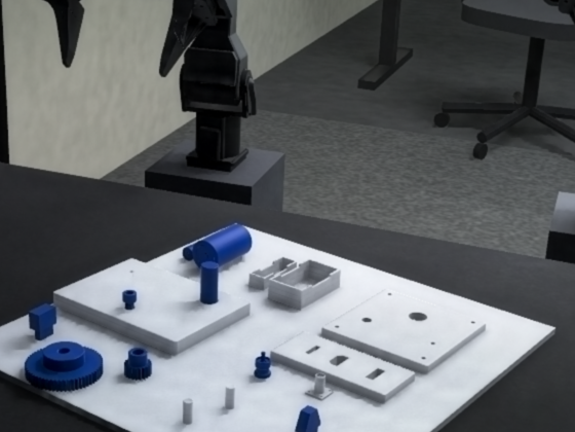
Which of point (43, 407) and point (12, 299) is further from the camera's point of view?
point (12, 299)

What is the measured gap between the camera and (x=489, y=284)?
1.18 metres

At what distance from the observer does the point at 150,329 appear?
40.01 inches

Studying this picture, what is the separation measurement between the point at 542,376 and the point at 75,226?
54.2 centimetres

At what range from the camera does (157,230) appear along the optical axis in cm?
127.7

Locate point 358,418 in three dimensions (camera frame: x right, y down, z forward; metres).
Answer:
(0.056, 0.160, 0.920)

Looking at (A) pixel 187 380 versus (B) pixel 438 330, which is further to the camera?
(B) pixel 438 330

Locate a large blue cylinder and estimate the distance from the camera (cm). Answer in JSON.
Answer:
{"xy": [228, 239], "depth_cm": 117.1}

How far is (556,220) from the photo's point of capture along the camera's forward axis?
4.479 ft

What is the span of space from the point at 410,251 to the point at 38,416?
0.48m

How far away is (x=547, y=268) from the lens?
4.024 ft

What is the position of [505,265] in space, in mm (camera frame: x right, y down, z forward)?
(231, 53, 1229)

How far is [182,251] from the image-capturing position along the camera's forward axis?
1212 mm

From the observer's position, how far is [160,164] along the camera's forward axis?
148.7cm

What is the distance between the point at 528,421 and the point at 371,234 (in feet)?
1.31

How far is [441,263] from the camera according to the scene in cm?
122.7

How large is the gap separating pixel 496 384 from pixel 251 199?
0.52m

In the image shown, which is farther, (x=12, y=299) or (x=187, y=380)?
(x=12, y=299)
